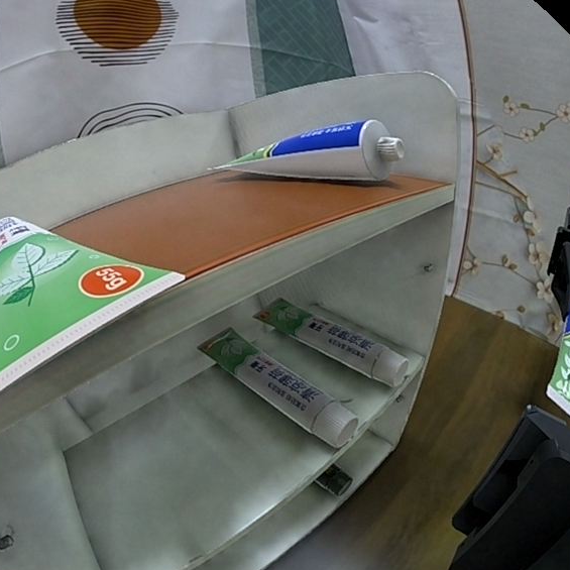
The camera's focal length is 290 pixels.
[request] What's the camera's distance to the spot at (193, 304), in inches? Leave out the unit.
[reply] 2.6
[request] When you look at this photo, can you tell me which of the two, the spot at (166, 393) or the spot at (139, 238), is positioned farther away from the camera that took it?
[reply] spot at (166, 393)
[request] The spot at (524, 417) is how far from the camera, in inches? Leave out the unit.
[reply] 3.0
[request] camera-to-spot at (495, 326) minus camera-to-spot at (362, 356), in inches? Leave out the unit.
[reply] 11.8
